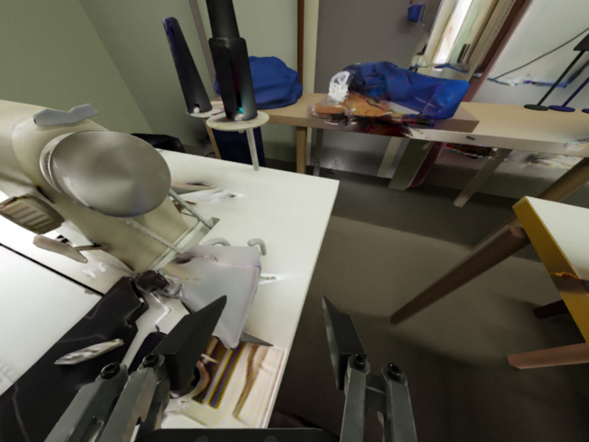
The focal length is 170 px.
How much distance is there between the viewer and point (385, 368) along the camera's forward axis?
7.2cm

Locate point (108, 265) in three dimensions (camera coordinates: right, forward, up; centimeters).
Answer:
(-30.5, 28.5, -7.3)

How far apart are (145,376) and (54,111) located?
24.2 cm

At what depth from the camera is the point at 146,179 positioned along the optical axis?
175 mm

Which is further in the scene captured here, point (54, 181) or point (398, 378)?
point (54, 181)

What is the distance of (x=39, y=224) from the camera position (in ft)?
0.583

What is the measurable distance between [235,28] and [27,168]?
0.281 meters

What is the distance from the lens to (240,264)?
0.733 feet

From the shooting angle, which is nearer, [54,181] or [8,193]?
[54,181]

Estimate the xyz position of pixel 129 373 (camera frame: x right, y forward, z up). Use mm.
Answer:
(-179, 188, -164)

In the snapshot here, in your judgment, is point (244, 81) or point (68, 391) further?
point (244, 81)

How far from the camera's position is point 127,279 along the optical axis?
26.1cm

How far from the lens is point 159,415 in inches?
2.84

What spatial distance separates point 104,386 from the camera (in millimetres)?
62

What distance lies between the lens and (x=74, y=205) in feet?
0.619

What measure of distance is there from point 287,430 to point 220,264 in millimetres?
198

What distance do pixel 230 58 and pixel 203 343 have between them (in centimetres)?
33.9
